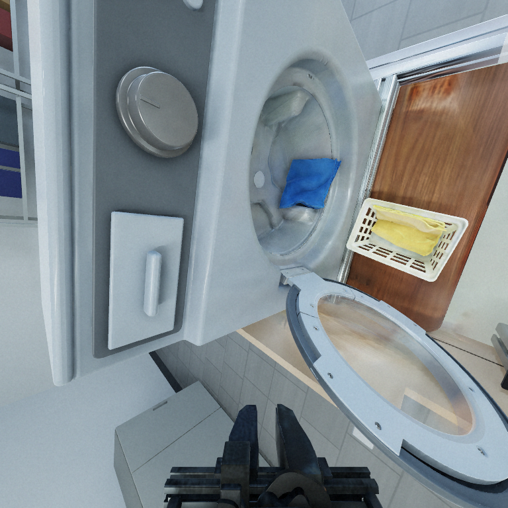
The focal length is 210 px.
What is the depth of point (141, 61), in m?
0.124
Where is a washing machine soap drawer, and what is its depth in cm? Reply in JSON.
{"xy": [137, 242], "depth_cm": 14.5}
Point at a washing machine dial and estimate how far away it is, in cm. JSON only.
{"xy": [141, 106], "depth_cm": 11.4}
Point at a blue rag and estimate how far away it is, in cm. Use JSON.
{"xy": [302, 174], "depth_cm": 40.1}
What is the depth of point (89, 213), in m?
0.127
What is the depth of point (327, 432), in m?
1.436
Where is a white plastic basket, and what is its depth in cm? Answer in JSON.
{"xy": [463, 223], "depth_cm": 30.2}
